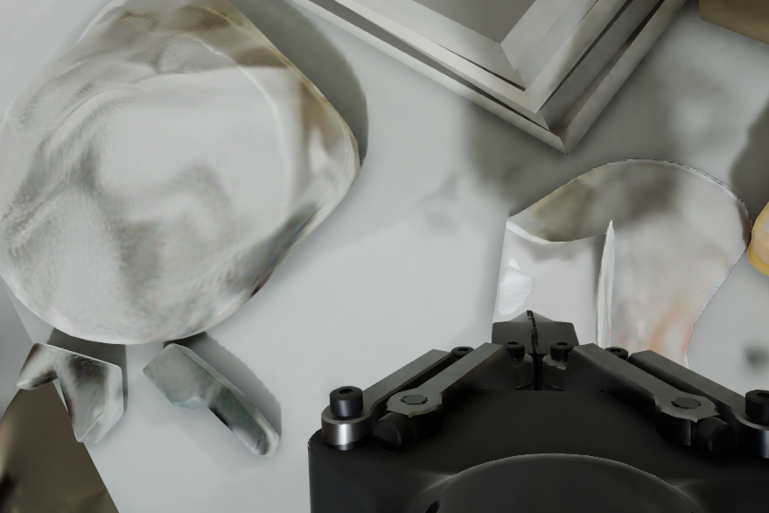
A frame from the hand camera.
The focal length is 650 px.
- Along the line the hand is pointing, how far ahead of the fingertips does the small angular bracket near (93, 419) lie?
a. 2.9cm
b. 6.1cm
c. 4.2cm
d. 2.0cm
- b
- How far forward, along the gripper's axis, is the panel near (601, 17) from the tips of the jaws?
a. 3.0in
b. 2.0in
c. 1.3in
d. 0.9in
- b
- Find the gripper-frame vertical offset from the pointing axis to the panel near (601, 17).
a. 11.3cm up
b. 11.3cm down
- a
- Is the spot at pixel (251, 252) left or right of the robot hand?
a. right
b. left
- b
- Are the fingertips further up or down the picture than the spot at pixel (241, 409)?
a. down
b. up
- b
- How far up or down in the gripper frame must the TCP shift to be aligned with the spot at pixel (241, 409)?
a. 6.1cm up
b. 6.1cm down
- b
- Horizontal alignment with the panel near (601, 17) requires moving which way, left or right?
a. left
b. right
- b
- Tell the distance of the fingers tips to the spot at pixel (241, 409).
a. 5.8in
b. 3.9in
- a
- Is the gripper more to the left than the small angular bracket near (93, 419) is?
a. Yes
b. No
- b
